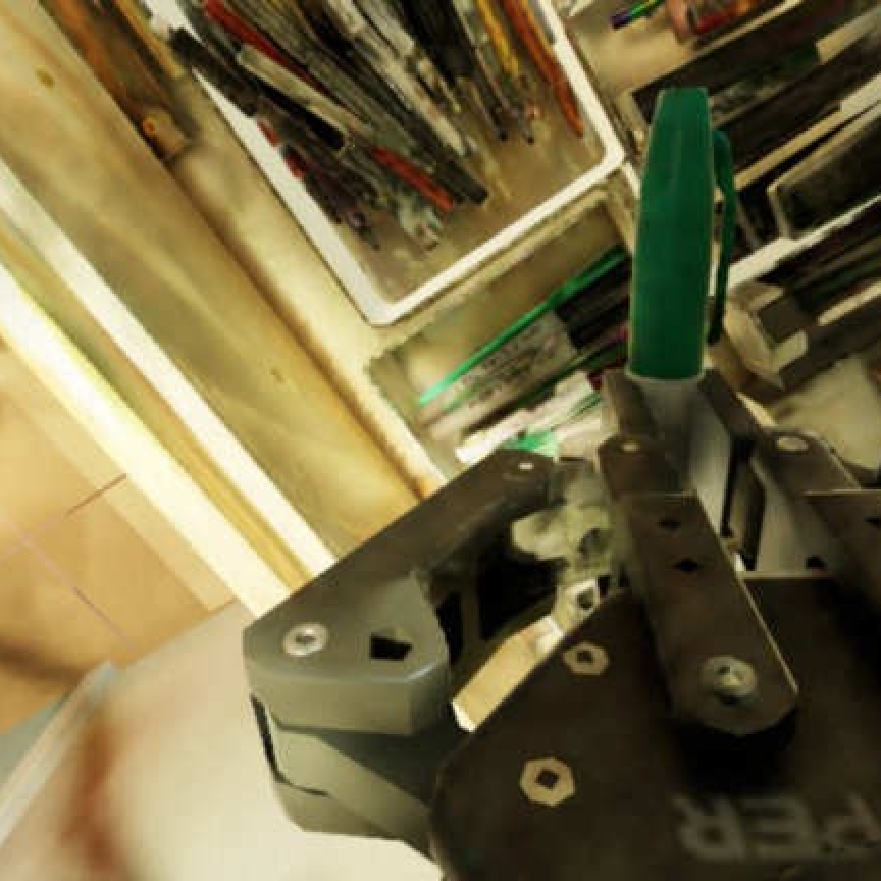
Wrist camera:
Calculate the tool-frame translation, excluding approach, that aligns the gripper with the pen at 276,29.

left 13.3 cm, up 8.4 cm

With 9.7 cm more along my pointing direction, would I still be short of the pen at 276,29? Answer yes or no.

yes

